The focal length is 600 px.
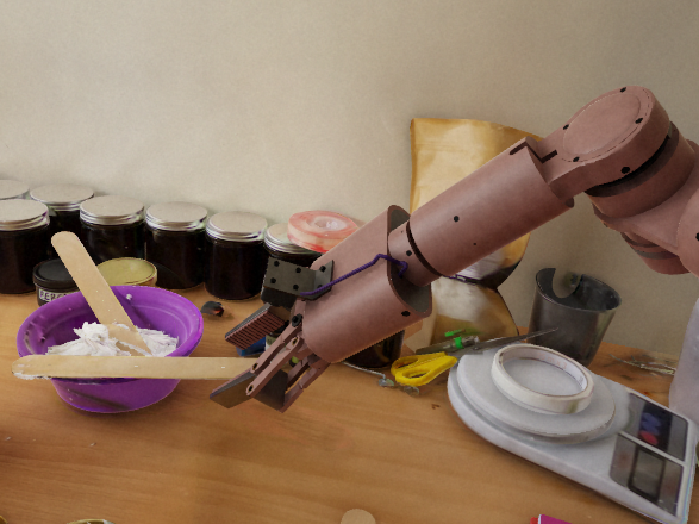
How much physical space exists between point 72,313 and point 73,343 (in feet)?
0.145

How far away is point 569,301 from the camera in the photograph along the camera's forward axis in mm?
730

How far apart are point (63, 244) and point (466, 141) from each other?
17.17 inches

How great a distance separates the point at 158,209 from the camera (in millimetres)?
734

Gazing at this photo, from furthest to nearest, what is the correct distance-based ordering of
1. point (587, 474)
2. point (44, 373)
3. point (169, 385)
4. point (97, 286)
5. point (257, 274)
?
1. point (257, 274)
2. point (97, 286)
3. point (169, 385)
4. point (587, 474)
5. point (44, 373)

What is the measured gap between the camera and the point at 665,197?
1.010 ft

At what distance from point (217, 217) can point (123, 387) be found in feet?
0.922

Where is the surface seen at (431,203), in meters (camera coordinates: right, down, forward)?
(0.050, -0.036, 0.364)

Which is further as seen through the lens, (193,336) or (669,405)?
(669,405)

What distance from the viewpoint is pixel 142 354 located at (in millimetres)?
564

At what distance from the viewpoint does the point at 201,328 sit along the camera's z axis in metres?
0.555

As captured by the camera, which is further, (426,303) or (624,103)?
(426,303)

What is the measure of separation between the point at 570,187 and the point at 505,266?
0.335 meters

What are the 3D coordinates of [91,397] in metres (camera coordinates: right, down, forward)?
(-0.219, 0.115, 0.509)

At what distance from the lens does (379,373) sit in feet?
2.026

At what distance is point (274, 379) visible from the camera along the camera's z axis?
43.4 centimetres

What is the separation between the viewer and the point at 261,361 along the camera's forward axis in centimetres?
43.0
